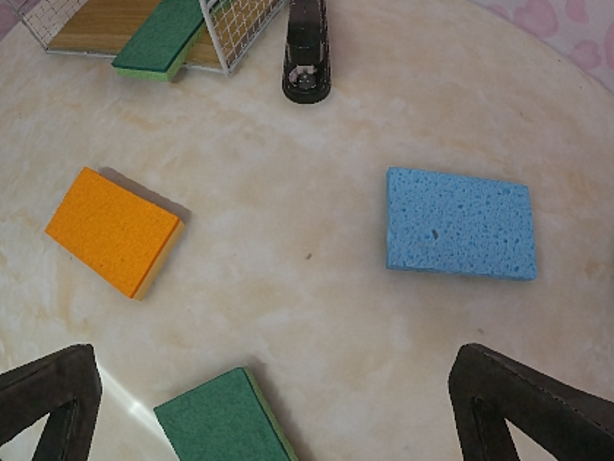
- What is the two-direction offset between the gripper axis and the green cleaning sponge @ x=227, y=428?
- Move 1.3 in left and 4.9 in down.
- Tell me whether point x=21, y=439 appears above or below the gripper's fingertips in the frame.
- In the frame, point x=21, y=439 is below the gripper's fingertips.
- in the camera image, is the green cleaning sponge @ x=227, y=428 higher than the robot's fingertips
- No.
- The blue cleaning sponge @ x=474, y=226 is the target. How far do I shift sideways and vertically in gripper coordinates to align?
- It's 5.5 in right and 0.6 in down.
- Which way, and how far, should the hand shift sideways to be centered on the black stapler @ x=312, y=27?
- Estimate: 1.0 in right.
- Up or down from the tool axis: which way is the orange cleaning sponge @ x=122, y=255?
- Move the gripper down.
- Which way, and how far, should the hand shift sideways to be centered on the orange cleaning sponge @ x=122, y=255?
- Estimate: 4.6 in left.
